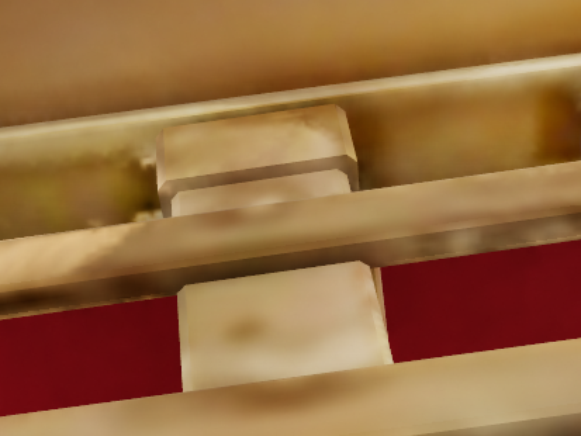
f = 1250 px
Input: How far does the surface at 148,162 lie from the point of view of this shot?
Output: 0.170 m.
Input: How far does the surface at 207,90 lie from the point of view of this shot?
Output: 0.180 m.
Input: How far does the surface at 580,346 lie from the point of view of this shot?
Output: 0.121 m.
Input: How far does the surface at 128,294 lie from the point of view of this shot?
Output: 0.141 m.
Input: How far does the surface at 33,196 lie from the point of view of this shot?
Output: 0.170 m.
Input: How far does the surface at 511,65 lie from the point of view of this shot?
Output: 0.177 m.
